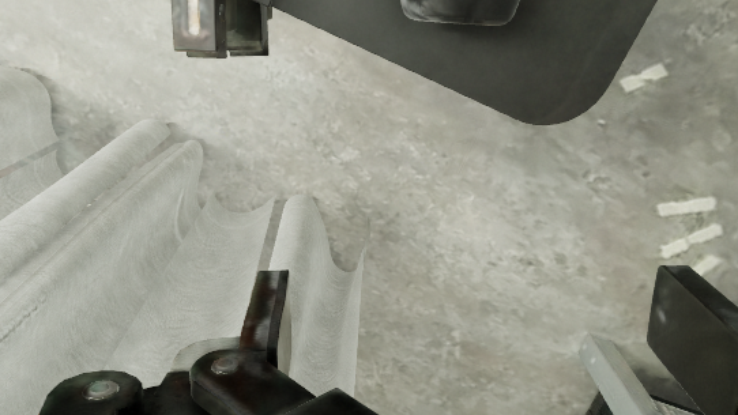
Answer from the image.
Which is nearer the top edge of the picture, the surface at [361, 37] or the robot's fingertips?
the surface at [361, 37]
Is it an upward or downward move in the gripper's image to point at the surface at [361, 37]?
up
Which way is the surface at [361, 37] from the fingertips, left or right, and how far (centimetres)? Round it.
left: 2 centimeters
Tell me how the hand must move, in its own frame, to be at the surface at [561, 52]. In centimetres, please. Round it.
right: 8 centimeters, up: 4 centimeters and forward: 17 centimeters
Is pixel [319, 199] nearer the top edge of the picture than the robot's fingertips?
yes
